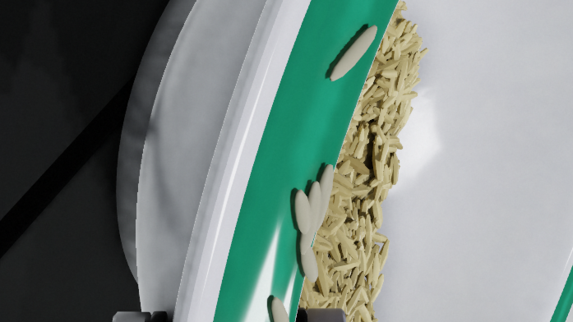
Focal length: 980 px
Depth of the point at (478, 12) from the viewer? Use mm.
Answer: 197 mm
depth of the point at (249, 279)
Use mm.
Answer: 86 mm
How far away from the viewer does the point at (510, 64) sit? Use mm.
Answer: 203 mm
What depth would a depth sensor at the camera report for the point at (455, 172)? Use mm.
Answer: 210 mm
